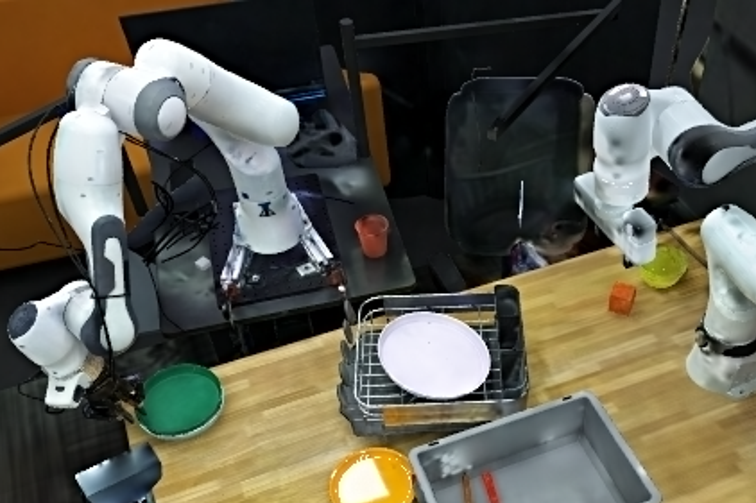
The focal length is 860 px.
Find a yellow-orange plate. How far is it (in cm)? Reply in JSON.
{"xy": [375, 494], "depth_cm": 171.5}
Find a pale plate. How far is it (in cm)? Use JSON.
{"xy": [448, 367], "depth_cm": 184.4}
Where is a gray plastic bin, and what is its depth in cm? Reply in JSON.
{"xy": [550, 500], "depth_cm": 170.0}
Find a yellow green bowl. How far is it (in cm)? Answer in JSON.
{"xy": [669, 255], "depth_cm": 213.2}
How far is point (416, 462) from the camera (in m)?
1.622
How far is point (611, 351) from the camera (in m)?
1.968
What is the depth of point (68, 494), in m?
2.586
